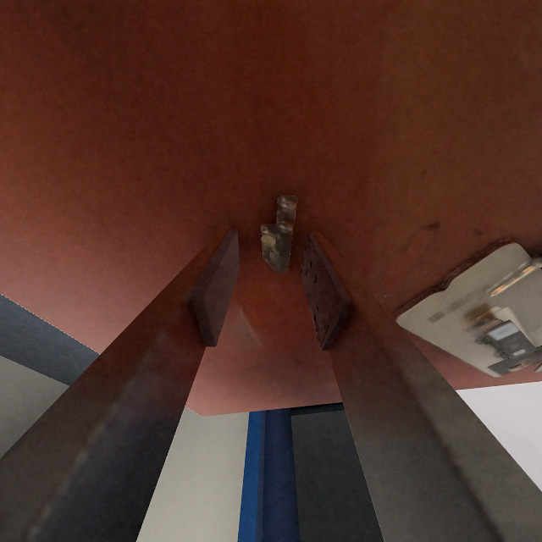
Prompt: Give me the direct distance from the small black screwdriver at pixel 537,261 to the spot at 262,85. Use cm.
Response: 15.9 cm

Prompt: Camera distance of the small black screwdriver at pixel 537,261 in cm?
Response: 8.6 cm

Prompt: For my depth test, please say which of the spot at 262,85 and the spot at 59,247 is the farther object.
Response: The spot at 59,247

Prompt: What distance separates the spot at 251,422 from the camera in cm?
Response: 112.4 cm

